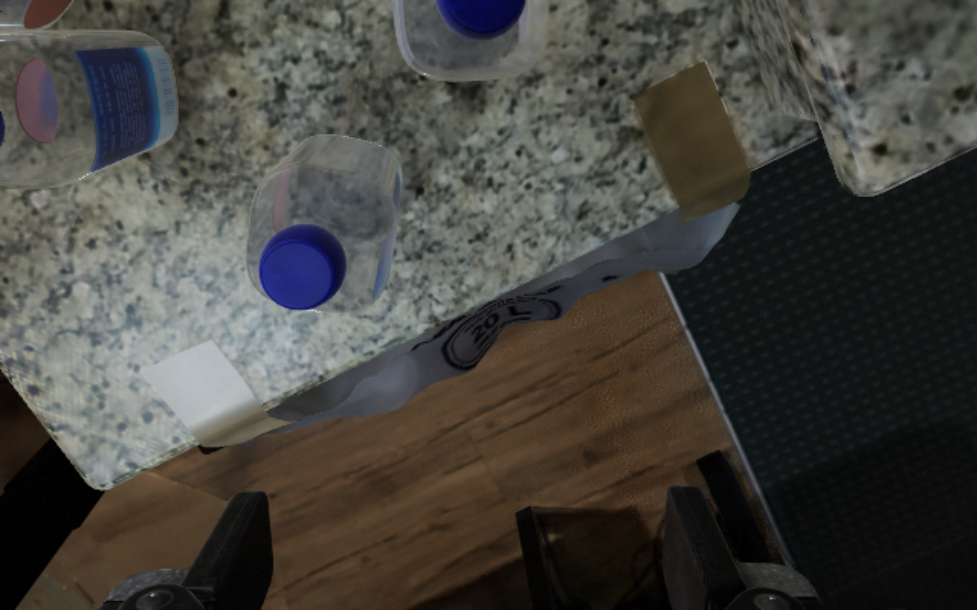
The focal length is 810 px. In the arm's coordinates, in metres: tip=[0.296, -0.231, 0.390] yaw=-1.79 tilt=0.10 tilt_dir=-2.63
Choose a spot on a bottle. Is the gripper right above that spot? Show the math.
Bottle: at (98, 104)
Where the gripper would land: (448, 222)
Offset right in the picture ≈ -0.145 m
Offset up in the picture ≈ 0.078 m
Picture right, in the arm's axes = (cos(yaw), sin(yaw)) = (cos(-1.79), sin(-1.79)) = (-0.217, -0.976)
Picture up, in the arm's axes = (-sin(yaw), cos(yaw)) = (0.976, -0.217)
Move = offset right × picture right + offset up × picture up = -0.145 × (-0.217, -0.976) + 0.078 × (0.976, -0.217) = (0.108, 0.125) m
Goal = tip + move = (0.296, -0.231) + (0.108, 0.125) = (0.404, -0.106) m
Distance to move = √(0.108² + 0.125²) = 0.165 m
Lined up (within 0.02 m)? 0.165 ≥ 0.02, so no
